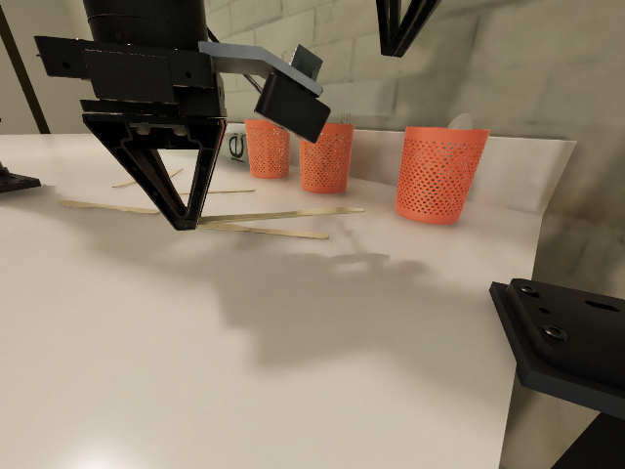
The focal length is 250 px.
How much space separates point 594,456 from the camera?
0.173m

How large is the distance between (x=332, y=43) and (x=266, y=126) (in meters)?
0.240

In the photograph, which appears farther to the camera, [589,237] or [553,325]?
[589,237]

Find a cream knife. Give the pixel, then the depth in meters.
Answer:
[105, 207], 0.319 meters

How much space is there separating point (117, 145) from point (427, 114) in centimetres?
45.6

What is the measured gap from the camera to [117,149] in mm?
143

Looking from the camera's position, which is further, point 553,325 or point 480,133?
point 480,133

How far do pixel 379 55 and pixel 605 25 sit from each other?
0.952 feet

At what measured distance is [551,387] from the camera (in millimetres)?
119

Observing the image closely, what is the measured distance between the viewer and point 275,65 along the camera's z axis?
133 mm

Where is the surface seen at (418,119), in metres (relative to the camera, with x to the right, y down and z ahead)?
(0.192, -0.207, 0.443)

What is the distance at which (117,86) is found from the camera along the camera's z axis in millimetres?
105

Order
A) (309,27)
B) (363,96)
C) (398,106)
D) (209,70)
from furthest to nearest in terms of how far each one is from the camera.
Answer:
(309,27) → (363,96) → (398,106) → (209,70)

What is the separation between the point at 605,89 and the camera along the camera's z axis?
29.6cm

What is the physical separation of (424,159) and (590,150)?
0.236 m

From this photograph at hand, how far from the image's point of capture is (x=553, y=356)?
4.72 inches

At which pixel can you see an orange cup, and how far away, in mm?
(332, 129), 370 mm

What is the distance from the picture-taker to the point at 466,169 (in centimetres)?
27.6

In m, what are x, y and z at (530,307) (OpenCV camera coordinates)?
(0.130, 0.043, 0.146)
